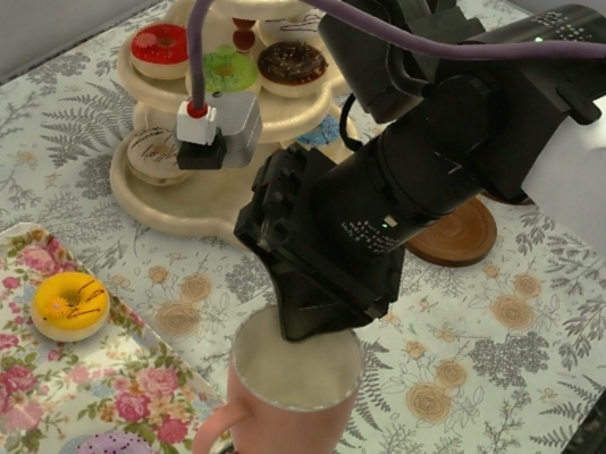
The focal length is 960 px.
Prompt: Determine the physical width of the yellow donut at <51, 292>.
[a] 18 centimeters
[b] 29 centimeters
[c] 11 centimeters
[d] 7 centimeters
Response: d

